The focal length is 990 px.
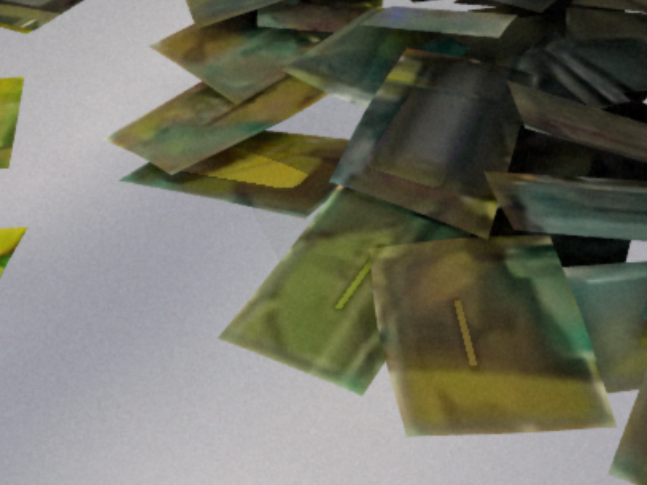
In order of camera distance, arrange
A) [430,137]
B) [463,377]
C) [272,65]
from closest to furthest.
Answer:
[463,377], [430,137], [272,65]

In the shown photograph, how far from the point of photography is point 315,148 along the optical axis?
193 mm

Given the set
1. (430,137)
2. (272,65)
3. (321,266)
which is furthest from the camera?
(272,65)

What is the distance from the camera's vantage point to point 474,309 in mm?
146

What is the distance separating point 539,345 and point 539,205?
0.091 ft

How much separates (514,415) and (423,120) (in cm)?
7.7

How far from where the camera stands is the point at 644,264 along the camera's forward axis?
15.6cm

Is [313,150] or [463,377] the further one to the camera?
[313,150]

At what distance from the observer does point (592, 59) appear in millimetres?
197

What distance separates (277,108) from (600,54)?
0.214 feet

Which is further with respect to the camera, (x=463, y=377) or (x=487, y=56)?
(x=487, y=56)

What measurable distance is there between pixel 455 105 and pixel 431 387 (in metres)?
0.076

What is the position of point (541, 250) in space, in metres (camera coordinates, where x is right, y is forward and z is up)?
(0.036, 0.161, -0.001)

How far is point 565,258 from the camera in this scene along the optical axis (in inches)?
6.69

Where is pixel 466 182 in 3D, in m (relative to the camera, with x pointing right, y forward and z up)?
(0.025, 0.174, 0.011)

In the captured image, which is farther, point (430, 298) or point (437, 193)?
point (437, 193)

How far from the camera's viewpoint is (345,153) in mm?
180

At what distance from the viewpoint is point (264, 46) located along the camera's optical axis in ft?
0.703

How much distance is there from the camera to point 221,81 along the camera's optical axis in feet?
0.675

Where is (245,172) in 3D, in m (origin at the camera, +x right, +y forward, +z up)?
(-0.015, 0.189, 0.013)

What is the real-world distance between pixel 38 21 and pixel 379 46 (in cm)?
10.1

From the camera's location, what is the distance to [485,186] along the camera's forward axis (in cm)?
17.3
